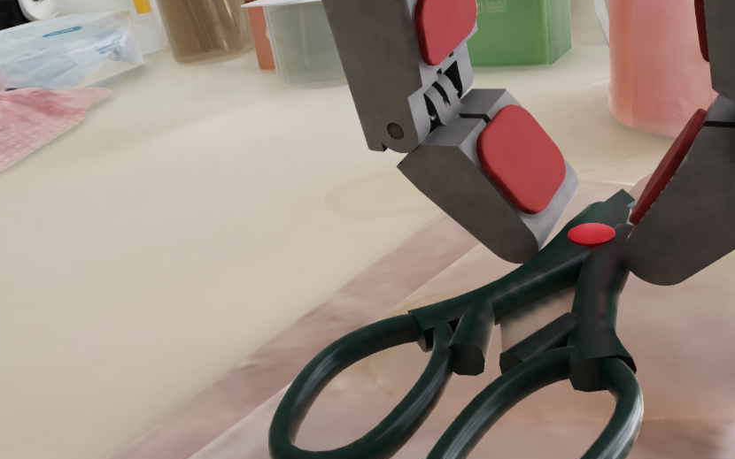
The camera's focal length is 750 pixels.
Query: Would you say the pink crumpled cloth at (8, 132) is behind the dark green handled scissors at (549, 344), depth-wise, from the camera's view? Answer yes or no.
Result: yes
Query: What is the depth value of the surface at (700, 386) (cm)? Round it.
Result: That's 20 cm.
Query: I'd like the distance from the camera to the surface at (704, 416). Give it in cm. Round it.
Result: About 19 cm.
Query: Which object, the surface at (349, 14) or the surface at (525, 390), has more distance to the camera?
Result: The surface at (349, 14) is the more distant one.
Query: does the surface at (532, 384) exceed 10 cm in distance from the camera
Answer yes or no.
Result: yes
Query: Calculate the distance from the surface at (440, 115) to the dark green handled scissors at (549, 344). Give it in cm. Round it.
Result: About 8 cm apart.
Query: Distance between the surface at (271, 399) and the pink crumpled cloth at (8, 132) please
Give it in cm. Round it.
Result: They're about 54 cm apart.
